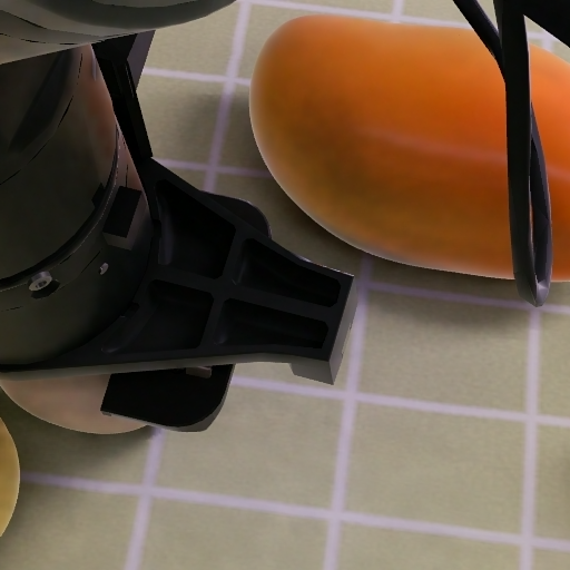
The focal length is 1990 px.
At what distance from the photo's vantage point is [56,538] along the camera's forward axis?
1.584ft

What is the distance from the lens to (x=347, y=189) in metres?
0.53

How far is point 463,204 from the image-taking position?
516mm

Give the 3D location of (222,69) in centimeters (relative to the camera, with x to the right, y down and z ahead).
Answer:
(-1.9, -6.5, 60.1)

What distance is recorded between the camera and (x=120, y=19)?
213 mm

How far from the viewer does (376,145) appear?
521 mm

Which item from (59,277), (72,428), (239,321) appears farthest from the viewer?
(72,428)

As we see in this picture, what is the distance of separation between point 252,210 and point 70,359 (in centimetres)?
5.9

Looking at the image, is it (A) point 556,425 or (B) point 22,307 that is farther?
(A) point 556,425

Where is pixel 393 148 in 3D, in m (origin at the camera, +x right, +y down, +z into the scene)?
(0.028, -0.036, 0.519)

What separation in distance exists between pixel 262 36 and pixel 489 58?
0.357 feet

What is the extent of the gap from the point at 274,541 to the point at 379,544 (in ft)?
0.08

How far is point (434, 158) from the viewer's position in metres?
0.52

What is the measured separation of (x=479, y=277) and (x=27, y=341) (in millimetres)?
180

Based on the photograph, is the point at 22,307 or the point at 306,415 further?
the point at 306,415

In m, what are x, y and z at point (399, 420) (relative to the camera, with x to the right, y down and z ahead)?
(0.029, 0.035, 0.513)

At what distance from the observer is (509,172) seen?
299mm

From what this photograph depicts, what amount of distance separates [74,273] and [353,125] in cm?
15.7

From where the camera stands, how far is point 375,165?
52.2 cm

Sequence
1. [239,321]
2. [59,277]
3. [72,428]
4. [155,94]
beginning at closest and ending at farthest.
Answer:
1. [59,277]
2. [239,321]
3. [72,428]
4. [155,94]

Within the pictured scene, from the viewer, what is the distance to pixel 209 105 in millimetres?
590

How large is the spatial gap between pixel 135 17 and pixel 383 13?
1.365 feet

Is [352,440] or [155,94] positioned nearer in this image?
[352,440]
